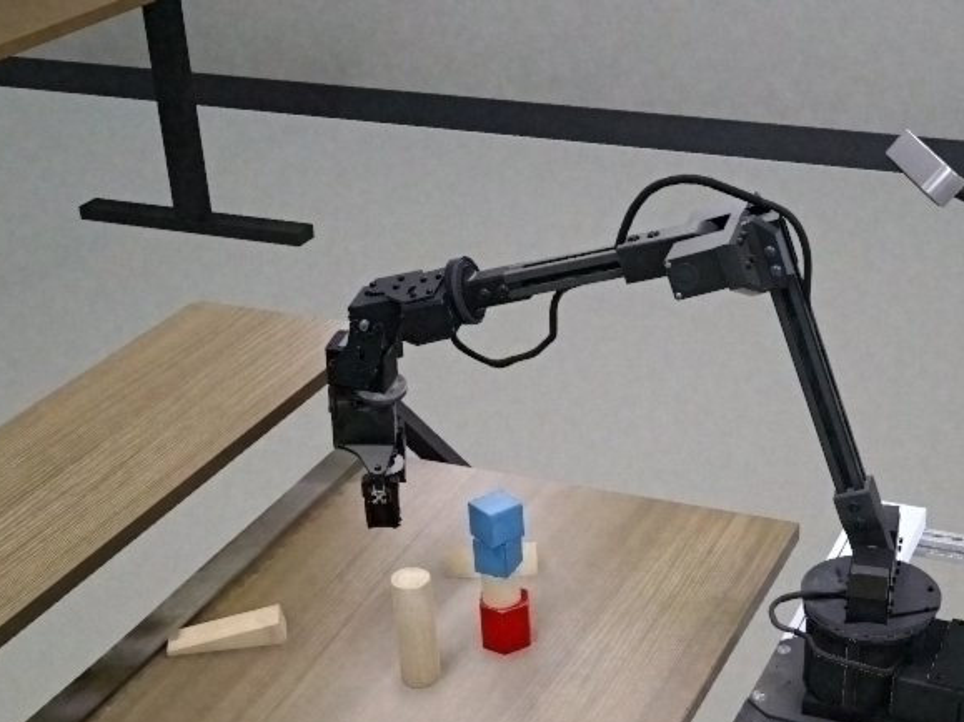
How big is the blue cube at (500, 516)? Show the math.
True size: about 4.5 cm
Edge pixels: (469, 529), (522, 508)
Apparent size = sqrt((522 - 469)^2 + (529 - 508)^2) = 57 px
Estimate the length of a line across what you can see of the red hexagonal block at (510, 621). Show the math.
True size: about 3.8 cm
Edge pixels: (481, 623), (531, 620)
Apparent size = sqrt((531 - 481)^2 + (623 - 620)^2) = 50 px
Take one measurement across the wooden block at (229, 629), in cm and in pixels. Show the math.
True size: about 9.3 cm
Edge pixels: (168, 637), (286, 623)
Apparent size = sqrt((286 - 168)^2 + (637 - 623)^2) = 119 px
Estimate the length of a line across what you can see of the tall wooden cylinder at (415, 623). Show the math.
True size: about 9.5 cm
Edge pixels: (409, 567), (422, 688)
Apparent size = sqrt((422 - 409)^2 + (688 - 567)^2) = 122 px
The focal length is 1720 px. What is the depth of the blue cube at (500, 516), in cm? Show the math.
Depth = focal length * true size / apparent size = 1720 * 4.5 / 57 = 135.8 cm
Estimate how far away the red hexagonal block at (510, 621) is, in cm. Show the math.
Depth = focal length * true size / apparent size = 1720 * 3.8 / 50 = 130.7 cm
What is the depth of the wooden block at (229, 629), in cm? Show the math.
Depth = focal length * true size / apparent size = 1720 * 9.3 / 119 = 134.4 cm
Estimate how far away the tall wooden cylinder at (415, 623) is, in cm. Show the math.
Depth = focal length * true size / apparent size = 1720 * 9.5 / 122 = 133.9 cm
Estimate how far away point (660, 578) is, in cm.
142.4
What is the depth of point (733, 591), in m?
1.40
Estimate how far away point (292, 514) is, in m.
1.53
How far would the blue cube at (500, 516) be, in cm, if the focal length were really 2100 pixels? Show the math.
Depth = focal length * true size / apparent size = 2100 * 4.5 / 57 = 165.8 cm
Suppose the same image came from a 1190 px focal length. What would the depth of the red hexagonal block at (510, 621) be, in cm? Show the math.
Depth = focal length * true size / apparent size = 1190 * 3.8 / 50 = 90.4 cm
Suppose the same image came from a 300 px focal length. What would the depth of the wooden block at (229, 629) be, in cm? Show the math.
Depth = focal length * true size / apparent size = 300 * 9.3 / 119 = 23.4 cm
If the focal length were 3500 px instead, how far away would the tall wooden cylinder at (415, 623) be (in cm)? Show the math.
Depth = focal length * true size / apparent size = 3500 * 9.5 / 122 = 272.5 cm
